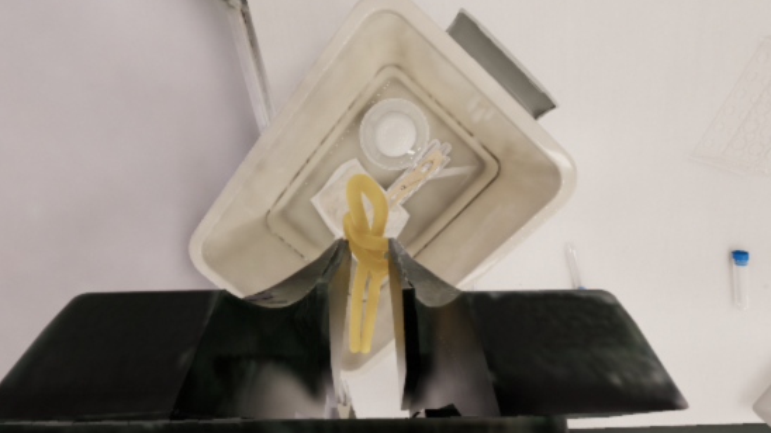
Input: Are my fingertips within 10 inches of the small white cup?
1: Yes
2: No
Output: 1
